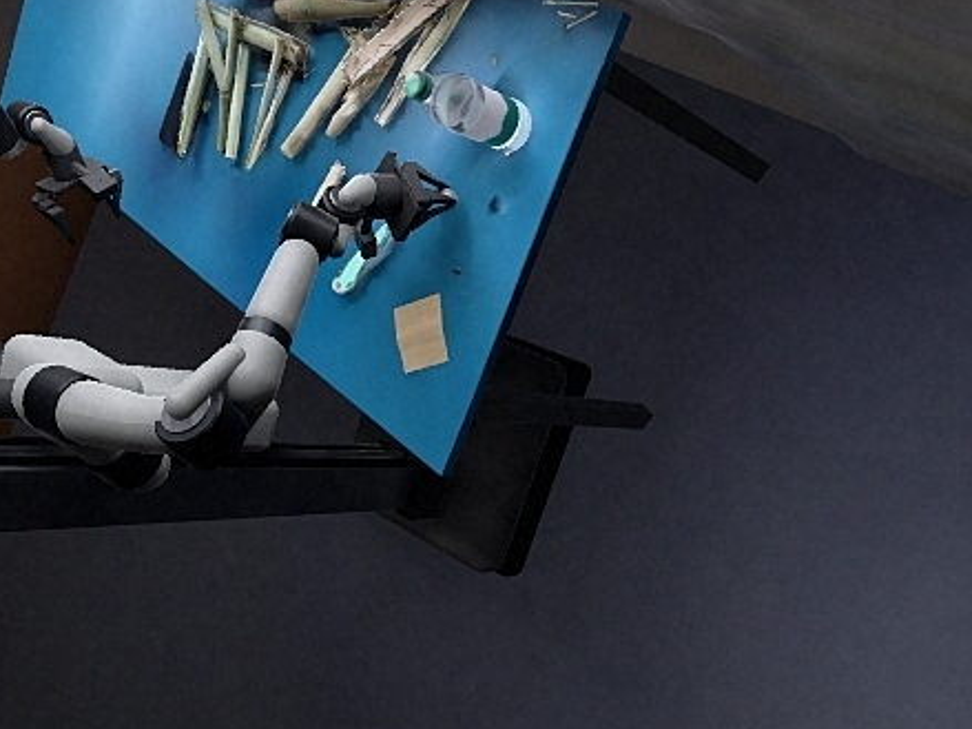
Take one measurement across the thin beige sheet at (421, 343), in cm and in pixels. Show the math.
Real span: about 9.8 cm
Opposite edges: (416, 301), (425, 367)
Apparent span = sqrt((425 - 416)^2 + (367 - 301)^2) = 67 px
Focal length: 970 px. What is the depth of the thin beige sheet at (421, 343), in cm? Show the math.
Depth = focal length * real span / apparent span = 970 * 9.8 / 67 = 141.9 cm
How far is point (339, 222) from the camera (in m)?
1.207
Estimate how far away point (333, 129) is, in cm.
148.0
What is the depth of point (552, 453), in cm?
202.0
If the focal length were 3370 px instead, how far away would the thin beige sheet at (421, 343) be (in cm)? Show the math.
Depth = focal length * real span / apparent span = 3370 * 9.8 / 67 = 492.9 cm
